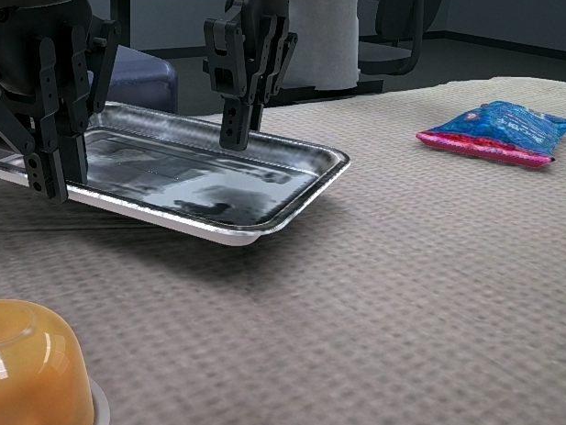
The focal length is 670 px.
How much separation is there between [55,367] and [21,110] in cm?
18.1

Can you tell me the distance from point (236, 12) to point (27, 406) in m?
0.325

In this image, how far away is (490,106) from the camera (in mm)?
742

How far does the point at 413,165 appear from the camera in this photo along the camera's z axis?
63.5 centimetres

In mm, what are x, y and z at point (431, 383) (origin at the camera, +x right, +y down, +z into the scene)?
(70, 81, 327)

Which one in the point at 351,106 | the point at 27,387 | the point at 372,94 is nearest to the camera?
the point at 27,387

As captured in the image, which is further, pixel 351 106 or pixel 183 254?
pixel 351 106

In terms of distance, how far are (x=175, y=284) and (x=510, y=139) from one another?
41.0cm

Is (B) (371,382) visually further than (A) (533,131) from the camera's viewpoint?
No

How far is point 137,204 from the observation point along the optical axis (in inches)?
15.30

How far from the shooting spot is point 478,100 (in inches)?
36.24

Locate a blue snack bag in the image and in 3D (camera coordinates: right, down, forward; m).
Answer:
(533, 139), at (0.245, -0.072, 0.677)

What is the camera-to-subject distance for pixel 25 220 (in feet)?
1.480

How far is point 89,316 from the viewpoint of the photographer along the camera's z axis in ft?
1.148

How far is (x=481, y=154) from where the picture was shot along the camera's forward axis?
26.48 inches

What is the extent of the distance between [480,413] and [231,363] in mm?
115

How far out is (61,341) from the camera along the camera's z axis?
254 mm

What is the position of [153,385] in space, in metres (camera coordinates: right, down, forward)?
(-0.059, 0.079, 0.303)

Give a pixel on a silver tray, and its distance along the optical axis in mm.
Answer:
[127, 175], 475 mm
